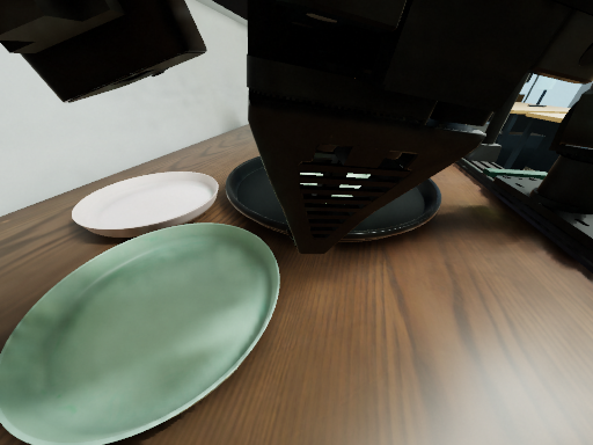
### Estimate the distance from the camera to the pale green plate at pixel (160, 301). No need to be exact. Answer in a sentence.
The camera is separated from the pale green plate at pixel (160, 301) by 18 cm.

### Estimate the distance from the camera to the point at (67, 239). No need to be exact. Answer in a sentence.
The camera is separated from the point at (67, 239) by 26 cm.

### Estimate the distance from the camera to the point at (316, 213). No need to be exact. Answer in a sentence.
The camera is separated from the point at (316, 213) by 9 cm.

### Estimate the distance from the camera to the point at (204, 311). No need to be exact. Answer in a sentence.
The camera is separated from the point at (204, 311) by 17 cm.

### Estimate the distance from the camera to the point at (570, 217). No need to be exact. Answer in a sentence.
The camera is separated from the point at (570, 217) by 25 cm.

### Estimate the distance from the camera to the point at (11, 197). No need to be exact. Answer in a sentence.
The camera is separated from the point at (11, 197) by 31 cm.

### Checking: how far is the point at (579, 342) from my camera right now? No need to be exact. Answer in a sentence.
From the viewpoint of this photo, the point at (579, 342) is 16 cm away.

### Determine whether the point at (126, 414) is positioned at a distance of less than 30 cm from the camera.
yes

